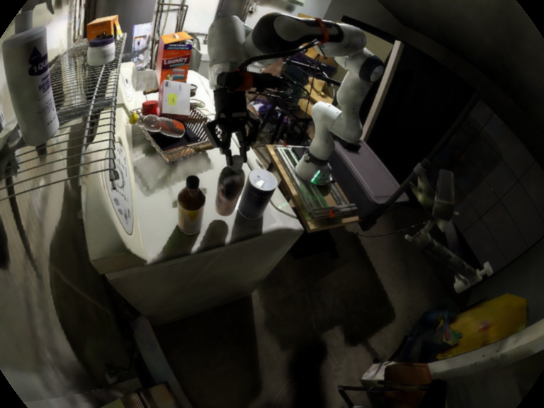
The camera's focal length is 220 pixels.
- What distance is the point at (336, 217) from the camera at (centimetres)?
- 108.8 centimeters
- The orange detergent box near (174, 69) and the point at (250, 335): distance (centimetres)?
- 164.6 centimeters
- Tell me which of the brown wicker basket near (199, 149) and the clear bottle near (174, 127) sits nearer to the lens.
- the brown wicker basket
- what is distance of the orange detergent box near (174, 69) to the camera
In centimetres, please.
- 95.8 centimeters
